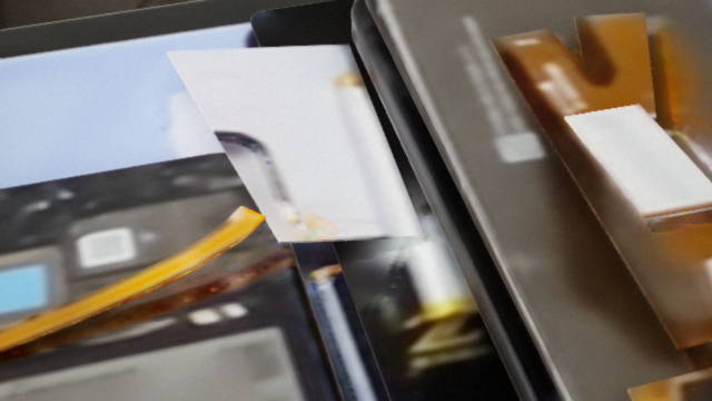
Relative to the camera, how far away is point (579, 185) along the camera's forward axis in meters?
0.285

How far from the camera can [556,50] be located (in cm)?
32.5

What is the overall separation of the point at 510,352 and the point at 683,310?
0.104 feet

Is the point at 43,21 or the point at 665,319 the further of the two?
the point at 43,21

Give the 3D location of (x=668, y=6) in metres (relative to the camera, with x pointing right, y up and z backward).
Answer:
(0.069, 0.043, -0.351)

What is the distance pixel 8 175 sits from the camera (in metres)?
0.333

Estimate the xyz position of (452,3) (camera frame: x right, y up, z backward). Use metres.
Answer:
(0.021, 0.044, -0.352)

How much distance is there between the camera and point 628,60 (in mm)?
322

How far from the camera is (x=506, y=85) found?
0.325 metres

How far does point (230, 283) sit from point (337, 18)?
10.6 centimetres

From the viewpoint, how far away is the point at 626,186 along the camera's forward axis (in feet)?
0.915

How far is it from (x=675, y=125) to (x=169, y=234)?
10.2 cm

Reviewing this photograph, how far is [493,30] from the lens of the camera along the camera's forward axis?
34.3cm

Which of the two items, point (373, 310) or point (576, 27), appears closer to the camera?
point (373, 310)

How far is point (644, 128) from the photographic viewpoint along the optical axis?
29.4 cm

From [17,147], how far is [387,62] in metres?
0.082

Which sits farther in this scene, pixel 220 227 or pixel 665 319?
pixel 220 227

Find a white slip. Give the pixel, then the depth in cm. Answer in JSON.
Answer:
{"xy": [287, 121], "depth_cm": 33.3}
